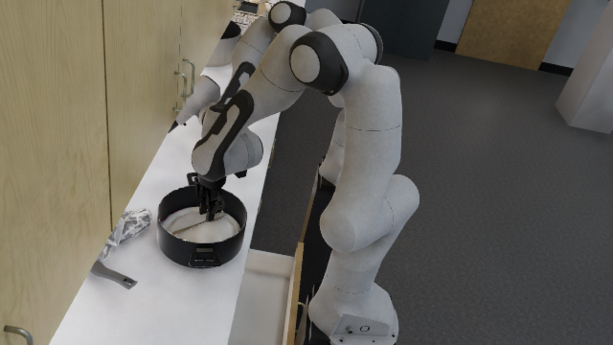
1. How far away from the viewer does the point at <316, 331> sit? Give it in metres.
1.21 m.
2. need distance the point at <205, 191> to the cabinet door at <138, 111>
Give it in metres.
0.44 m.
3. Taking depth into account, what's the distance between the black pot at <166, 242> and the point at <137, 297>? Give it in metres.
0.16 m.
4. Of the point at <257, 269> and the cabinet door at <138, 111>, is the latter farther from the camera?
No.
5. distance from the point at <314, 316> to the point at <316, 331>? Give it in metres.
0.03 m.
